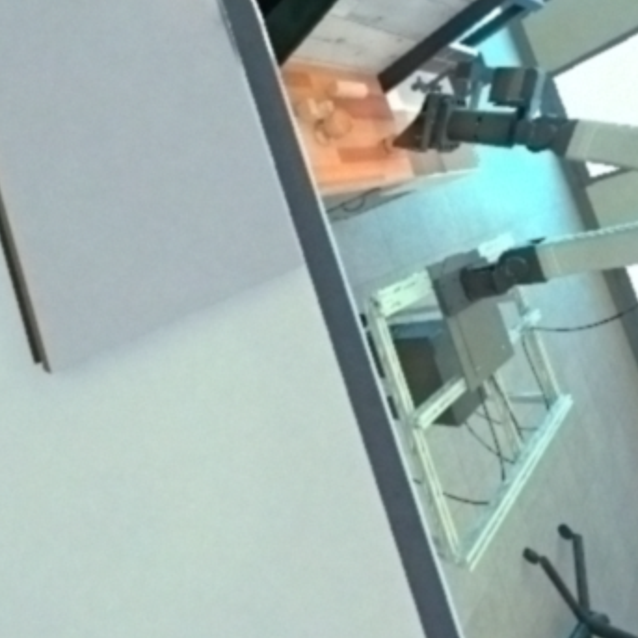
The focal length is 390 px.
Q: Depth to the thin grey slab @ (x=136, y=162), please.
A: ~26.5 centimeters.
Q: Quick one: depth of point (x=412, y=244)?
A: ~169.5 centimeters.
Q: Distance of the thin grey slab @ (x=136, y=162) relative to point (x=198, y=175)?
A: ~4.8 centimeters.
